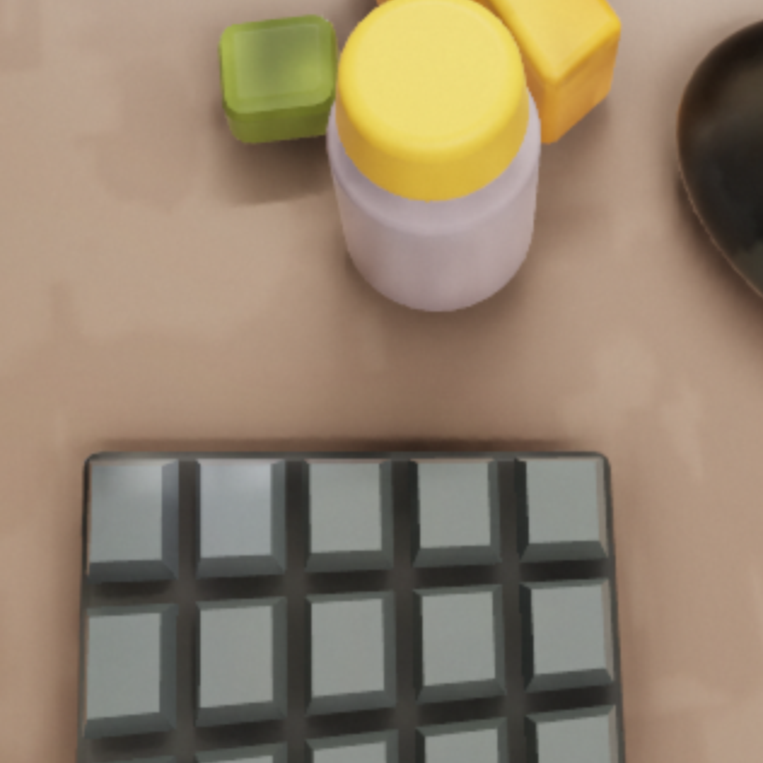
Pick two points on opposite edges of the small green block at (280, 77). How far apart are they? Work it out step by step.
Physical size ~ 2.5 cm
Endpoints: (273, 19), (288, 139)
Size in pixels = sqrt((288 - 273)**2 + (139 - 19)**2) = 121 px
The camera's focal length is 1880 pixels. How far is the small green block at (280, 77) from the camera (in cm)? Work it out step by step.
Depth = focal length * physical size / size in pixels = 1880 * 2.5 / 121 = 38.8 cm
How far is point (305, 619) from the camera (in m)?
0.332
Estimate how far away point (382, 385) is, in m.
0.367
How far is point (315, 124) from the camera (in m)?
0.377
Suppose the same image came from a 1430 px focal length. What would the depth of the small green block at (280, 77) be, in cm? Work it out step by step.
Depth = focal length * physical size / size in pixels = 1430 * 2.5 / 121 = 29.5 cm
